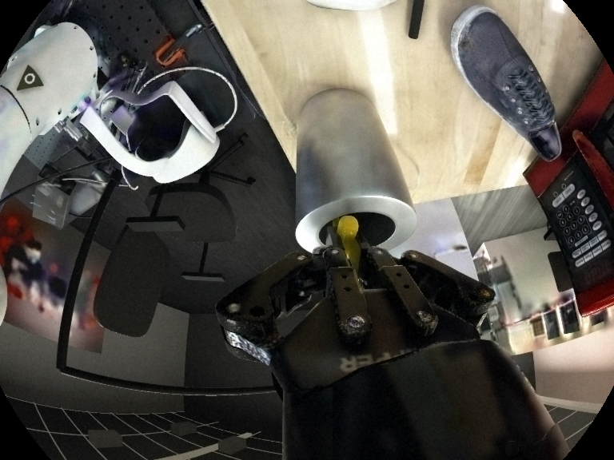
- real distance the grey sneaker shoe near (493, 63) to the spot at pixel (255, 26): 9.0 inches
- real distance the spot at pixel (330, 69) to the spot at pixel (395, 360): 9.9 inches
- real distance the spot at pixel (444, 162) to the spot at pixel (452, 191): 3.4 inches
